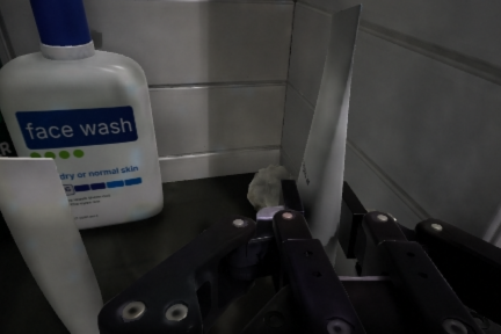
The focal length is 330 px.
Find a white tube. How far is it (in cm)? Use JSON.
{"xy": [14, 179], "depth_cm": 13.6}
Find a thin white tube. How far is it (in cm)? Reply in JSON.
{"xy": [321, 188], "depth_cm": 12.9}
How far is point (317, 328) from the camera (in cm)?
6.8
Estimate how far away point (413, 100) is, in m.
0.167
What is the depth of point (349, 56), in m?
0.103
